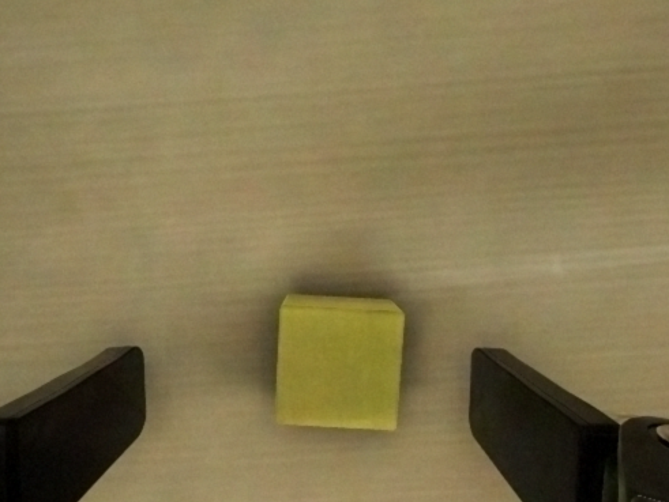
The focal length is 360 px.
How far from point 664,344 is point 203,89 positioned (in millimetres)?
152

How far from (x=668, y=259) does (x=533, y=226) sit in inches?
1.59

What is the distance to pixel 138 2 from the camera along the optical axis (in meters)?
0.10

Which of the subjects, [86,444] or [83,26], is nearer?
[86,444]

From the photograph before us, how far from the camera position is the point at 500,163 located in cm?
10.5

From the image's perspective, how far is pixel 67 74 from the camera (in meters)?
0.10

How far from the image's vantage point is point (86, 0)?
0.10 metres

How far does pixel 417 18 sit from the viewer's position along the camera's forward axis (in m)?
0.10

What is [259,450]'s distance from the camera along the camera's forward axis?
0.350ft

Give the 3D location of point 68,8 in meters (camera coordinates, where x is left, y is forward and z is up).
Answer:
(0.073, 0.099, 0.066)

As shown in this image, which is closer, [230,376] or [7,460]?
[7,460]

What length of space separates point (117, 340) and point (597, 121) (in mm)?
151

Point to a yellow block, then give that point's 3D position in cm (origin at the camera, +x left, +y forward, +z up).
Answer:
(318,384), at (0.4, 8.8, -3.3)

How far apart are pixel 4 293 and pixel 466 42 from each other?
0.492 feet

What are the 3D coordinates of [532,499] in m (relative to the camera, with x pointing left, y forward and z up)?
(-0.034, 0.062, -0.043)

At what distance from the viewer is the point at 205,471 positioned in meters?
0.11

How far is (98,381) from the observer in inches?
2.67

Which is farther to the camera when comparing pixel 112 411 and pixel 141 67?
pixel 141 67
